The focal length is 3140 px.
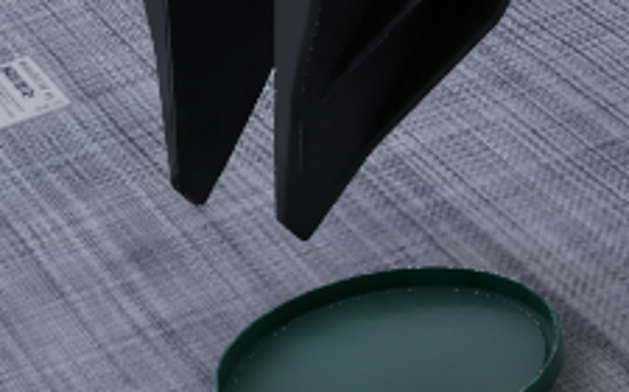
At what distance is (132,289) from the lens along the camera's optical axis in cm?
84.4

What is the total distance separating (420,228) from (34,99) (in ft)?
0.55

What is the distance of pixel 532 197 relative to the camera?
0.85 metres

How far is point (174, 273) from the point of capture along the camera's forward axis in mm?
848

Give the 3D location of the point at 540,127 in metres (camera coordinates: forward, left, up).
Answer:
(0.888, -0.064, 0.019)

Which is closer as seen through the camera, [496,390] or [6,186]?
[496,390]

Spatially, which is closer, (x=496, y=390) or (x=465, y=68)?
(x=496, y=390)

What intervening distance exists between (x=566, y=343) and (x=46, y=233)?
17.4 cm

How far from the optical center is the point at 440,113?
90.8 cm

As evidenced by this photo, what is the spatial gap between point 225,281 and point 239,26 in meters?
0.07

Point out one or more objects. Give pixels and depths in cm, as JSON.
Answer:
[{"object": "dark green disc", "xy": [356, 357], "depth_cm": 78.6}]

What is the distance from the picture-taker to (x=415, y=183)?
87.1 cm

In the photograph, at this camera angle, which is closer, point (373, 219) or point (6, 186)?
point (373, 219)

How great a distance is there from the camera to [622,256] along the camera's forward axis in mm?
814

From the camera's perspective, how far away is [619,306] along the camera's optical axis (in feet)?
2.60

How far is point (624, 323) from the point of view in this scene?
2.570ft

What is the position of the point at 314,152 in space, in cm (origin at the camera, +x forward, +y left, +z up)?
(77.6, 0.0, 1.1)

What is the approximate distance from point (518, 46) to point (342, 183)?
169mm
